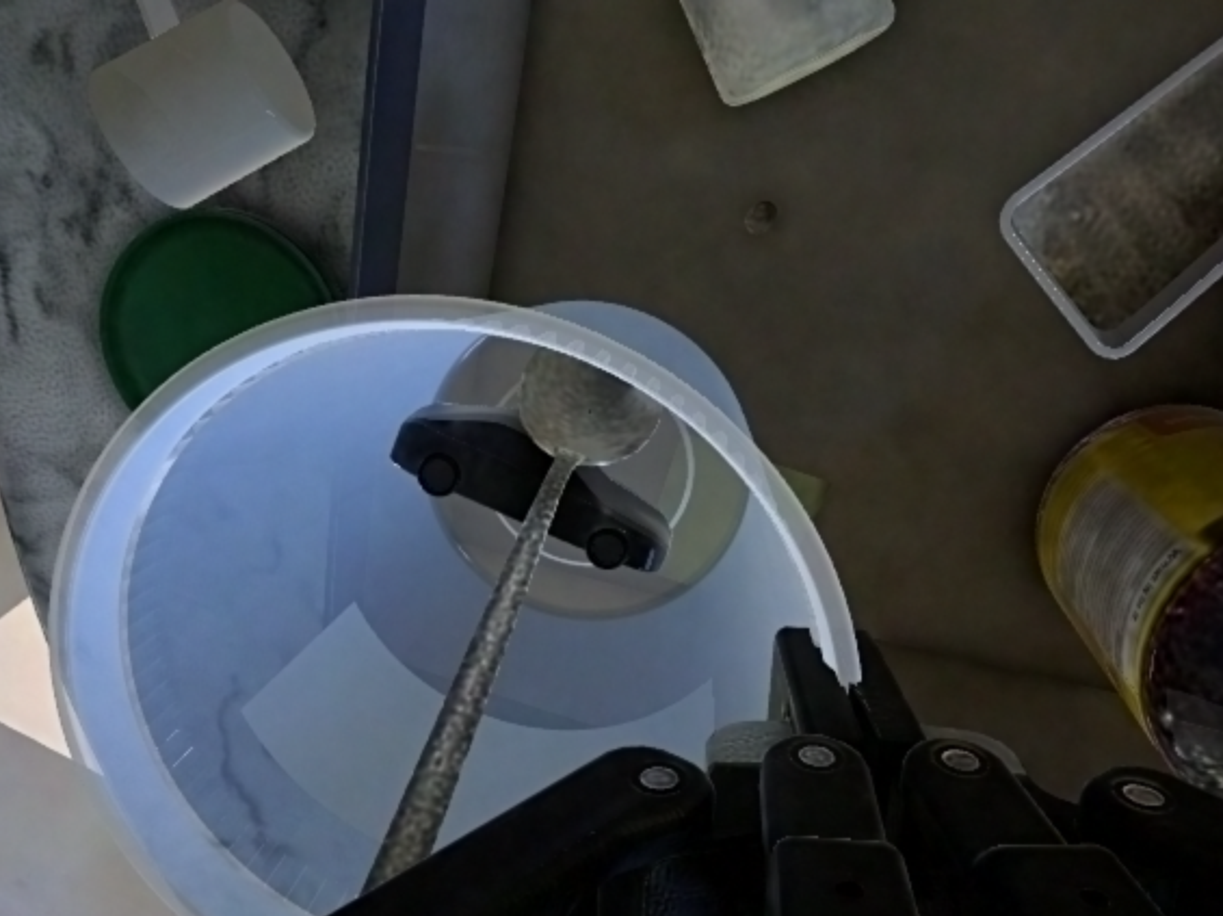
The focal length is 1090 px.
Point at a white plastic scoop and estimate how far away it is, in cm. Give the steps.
Position in the image: (247, 89)
Edges: (106, 136), (278, 39)
Size in pixels = sqrt((278 - 106)^2 + (136 - 39)^2) = 197 px
Physical size: about 6.1 cm
Depth = focal length * physical size / size in pixels = 1090 * 6.1 / 197 = 33.8 cm
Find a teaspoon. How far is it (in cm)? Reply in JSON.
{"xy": [617, 416], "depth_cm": 26.2}
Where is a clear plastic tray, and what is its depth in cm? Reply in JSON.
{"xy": [1105, 260], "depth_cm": 33.3}
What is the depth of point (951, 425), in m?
0.355
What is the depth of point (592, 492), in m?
0.256
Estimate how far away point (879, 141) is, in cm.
33.3
